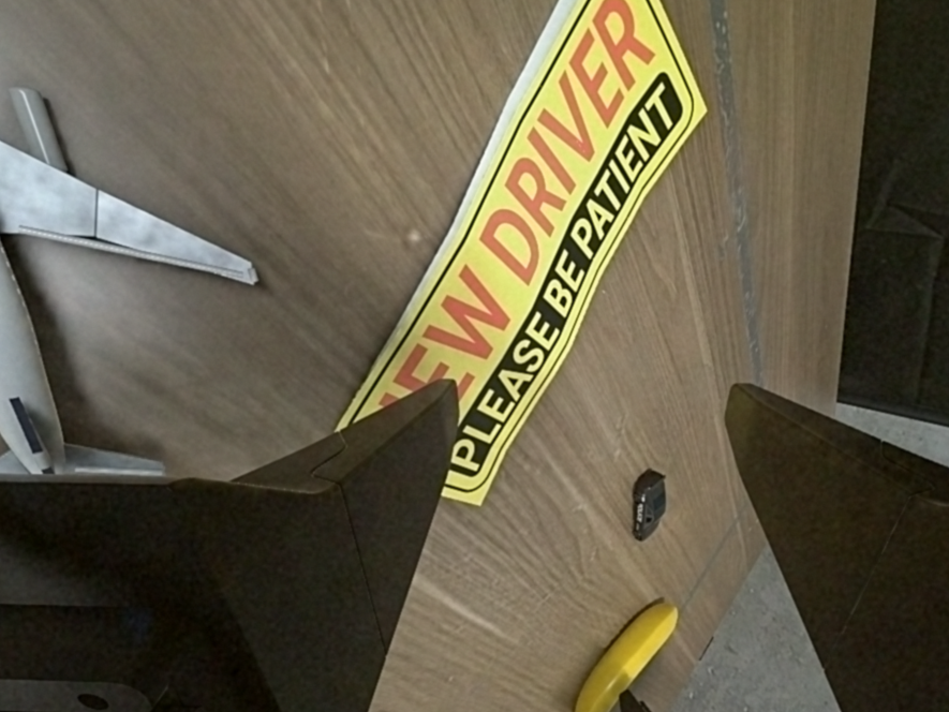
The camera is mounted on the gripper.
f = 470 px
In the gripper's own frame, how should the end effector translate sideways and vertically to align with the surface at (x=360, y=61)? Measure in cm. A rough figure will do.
left by 8 cm, up by 8 cm
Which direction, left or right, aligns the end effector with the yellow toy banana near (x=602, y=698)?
right
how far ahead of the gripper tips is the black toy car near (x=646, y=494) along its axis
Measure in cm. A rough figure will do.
21 cm
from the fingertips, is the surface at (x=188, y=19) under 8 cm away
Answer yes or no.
no
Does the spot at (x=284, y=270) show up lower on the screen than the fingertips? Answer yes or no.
no
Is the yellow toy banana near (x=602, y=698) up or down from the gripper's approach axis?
down
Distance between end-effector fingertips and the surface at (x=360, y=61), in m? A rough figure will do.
0.15 m
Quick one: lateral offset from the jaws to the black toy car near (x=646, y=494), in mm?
right by 68 mm
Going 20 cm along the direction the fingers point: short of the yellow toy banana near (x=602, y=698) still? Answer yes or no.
no
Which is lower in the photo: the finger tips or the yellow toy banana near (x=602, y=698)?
the yellow toy banana near (x=602, y=698)
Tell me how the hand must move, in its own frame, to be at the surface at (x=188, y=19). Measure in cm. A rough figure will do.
left by 11 cm, up by 8 cm, forward by 6 cm
